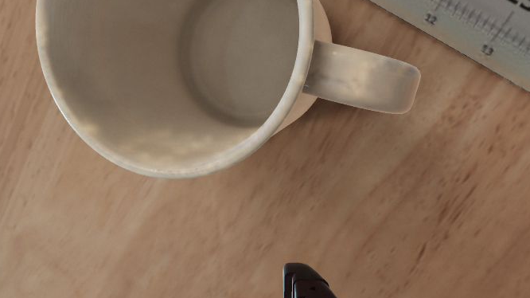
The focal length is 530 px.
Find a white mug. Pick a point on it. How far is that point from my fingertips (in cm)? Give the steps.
Where the fingertips would meet: at (237, 272), depth ≈ 14.9 cm
White mug: at (226, 74), depth ≈ 23.6 cm
Ahead = object depth − fingertip depth = 23.6 − 14.9 = 8.7 cm
Right of the fingertips ≈ -0.8 cm
Down from the fingertips ≈ -8.0 cm
Straight-line distance = √(ahead² + right² + down²) = √(8.7² + (-0.8)² + (-8.0)²) = 11.8 cm
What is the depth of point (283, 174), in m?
0.247
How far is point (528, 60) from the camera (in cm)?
20.9
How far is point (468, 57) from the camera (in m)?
0.216
